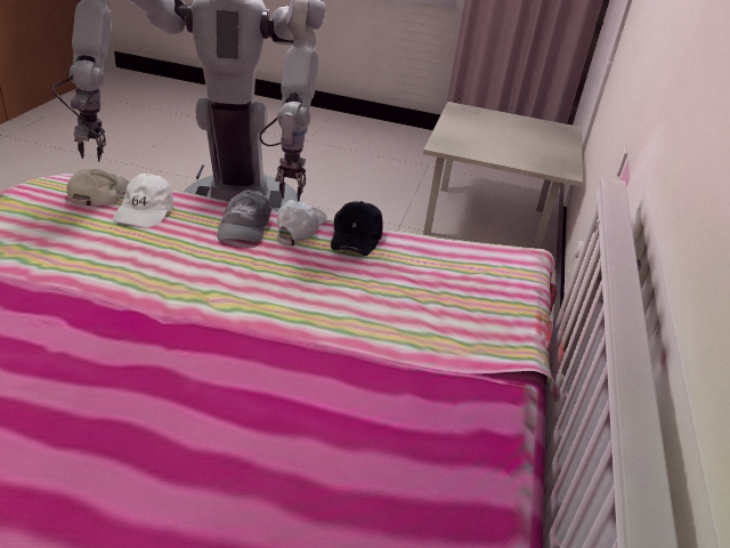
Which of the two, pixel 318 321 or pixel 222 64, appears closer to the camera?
pixel 318 321

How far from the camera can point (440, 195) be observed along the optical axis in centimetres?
378.8

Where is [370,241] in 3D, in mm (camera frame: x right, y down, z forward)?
(18, -112, 2242)

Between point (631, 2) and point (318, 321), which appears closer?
point (318, 321)

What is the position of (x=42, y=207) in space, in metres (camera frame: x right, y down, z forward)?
(-1.122, -0.232, 2.271)

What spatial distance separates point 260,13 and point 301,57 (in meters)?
0.457

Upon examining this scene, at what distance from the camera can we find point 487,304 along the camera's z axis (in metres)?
1.988

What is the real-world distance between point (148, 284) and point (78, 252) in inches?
11.69

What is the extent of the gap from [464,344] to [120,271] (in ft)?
3.533

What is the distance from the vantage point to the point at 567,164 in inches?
121.79

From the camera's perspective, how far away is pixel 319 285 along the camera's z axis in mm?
2033

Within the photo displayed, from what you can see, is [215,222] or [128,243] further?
[215,222]

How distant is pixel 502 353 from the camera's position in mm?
1792

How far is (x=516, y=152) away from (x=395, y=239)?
45.24 inches

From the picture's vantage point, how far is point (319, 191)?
3.682m

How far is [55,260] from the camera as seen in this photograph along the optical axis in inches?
80.04

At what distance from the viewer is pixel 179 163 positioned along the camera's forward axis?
3784 millimetres
